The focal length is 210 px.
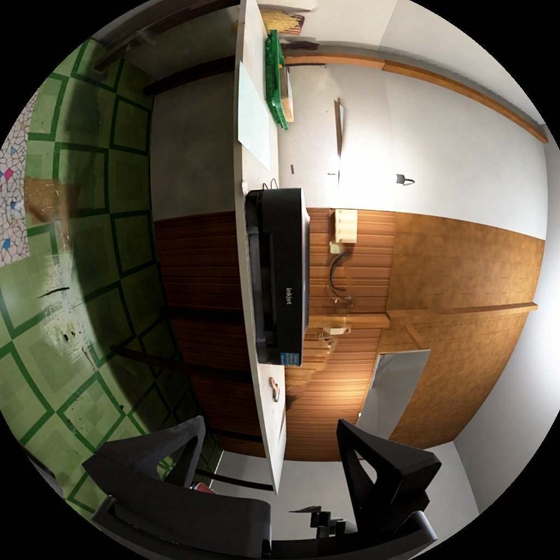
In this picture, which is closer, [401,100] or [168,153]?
[401,100]

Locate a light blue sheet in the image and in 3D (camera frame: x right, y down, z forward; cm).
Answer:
[251,120], at (-6.6, -36.7, 38.9)

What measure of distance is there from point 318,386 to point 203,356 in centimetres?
75.1

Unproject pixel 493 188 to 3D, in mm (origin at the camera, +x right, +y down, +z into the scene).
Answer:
(1166, -497, 659)

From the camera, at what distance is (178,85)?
2.303 ft

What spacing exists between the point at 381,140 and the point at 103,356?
4.962 feet

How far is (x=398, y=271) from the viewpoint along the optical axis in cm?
90.0

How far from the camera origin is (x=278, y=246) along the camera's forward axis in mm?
407

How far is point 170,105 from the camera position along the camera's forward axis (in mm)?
753

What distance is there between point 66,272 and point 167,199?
2.017 feet

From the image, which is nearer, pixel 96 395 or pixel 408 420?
pixel 96 395

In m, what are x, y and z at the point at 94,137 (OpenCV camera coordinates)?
(-0.754, -0.578, 0.483)

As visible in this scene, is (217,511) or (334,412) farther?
(334,412)

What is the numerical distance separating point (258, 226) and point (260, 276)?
0.11 m

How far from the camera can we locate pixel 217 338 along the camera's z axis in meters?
1.17

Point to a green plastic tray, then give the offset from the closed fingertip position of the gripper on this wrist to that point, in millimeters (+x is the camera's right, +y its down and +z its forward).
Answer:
(275, 59), offset (-9, -833, 319)

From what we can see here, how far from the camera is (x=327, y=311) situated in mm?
1021

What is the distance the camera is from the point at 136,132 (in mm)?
716

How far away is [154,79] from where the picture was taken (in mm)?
670
